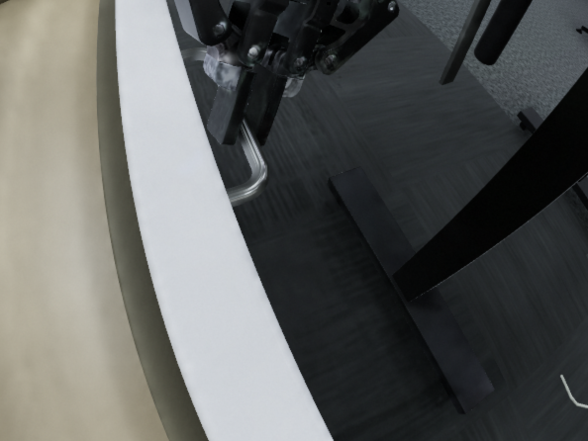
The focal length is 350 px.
* **distant one of the surface at (70,422), the surface at (152,101):** the surface at (70,422)
* **the surface at (115,289) depth:** 15cm
* **larger camera distance the surface at (489,93) or the surface at (146,346):** the surface at (489,93)
* **distance camera to the surface at (182,175):** 7cm
* **the surface at (227,230) depth estimate:** 6cm
